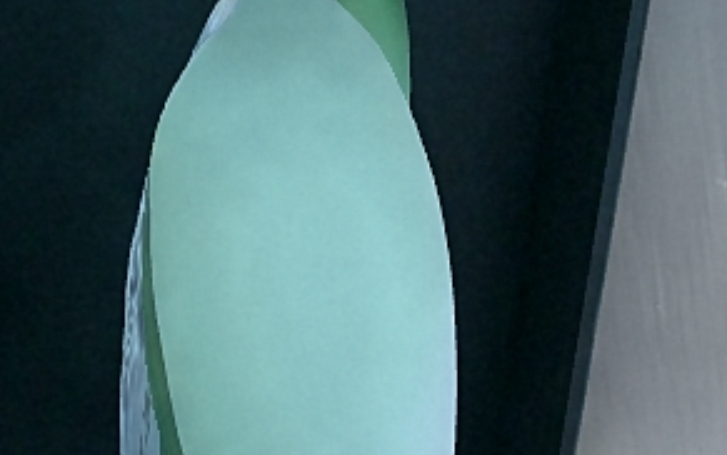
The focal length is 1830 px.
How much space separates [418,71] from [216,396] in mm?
214

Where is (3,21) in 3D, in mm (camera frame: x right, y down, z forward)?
(-68, -39, 348)

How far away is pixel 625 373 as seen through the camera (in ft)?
1.243

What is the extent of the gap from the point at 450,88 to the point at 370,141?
6.81 inches

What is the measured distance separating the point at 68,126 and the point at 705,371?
5.49 inches

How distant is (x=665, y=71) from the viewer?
359mm

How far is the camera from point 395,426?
0.598 ft

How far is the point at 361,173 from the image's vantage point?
17.8cm

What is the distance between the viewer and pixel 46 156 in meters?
0.357

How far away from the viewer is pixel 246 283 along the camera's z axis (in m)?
0.154

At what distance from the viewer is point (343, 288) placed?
171mm

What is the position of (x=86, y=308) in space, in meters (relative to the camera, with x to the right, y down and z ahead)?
(-0.056, 0.016, 0.367)

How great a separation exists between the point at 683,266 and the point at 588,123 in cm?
5.1

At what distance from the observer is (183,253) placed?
14.2cm

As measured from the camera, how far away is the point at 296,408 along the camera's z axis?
0.160 metres

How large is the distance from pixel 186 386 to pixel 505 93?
0.224m

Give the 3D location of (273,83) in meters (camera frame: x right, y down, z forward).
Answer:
(-0.008, -0.013, 0.168)
